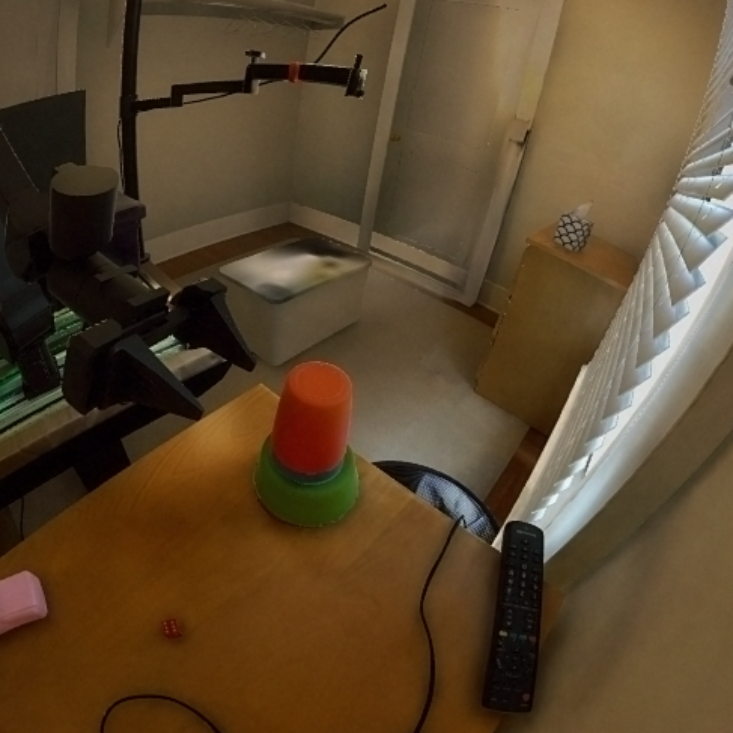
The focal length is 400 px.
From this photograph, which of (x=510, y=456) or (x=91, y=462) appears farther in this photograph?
(x=510, y=456)

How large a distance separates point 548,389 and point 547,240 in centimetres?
61.6

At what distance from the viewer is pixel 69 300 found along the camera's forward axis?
27.9cm

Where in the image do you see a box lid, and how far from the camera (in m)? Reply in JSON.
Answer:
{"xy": [262, 279], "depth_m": 1.655}

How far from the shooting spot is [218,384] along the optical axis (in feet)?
5.351

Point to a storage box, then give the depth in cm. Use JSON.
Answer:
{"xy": [342, 295], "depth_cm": 190.3}

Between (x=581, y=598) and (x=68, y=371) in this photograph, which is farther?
(x=581, y=598)

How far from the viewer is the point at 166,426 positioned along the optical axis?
140.8cm

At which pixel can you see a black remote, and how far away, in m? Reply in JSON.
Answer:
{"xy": [515, 590], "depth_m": 0.339}

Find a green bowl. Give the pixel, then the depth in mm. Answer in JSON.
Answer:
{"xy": [295, 501], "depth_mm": 376}

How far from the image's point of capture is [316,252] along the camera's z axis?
1948 mm

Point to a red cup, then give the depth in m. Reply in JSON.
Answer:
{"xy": [324, 395], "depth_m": 0.329}

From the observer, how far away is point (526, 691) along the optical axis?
10.07 inches

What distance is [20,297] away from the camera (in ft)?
1.222

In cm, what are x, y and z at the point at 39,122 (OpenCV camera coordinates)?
(-58.5, -46.0, 47.2)

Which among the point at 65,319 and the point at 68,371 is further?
the point at 65,319

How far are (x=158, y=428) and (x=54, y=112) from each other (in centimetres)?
117.6

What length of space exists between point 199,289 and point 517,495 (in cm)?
139.2

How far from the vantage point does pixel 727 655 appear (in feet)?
0.341

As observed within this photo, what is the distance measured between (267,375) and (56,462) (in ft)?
4.045

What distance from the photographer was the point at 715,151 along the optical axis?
694 mm

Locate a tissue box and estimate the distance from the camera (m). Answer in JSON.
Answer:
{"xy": [575, 238], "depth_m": 1.364}

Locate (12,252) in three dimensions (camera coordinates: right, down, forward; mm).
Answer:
(-323, -115, 262)
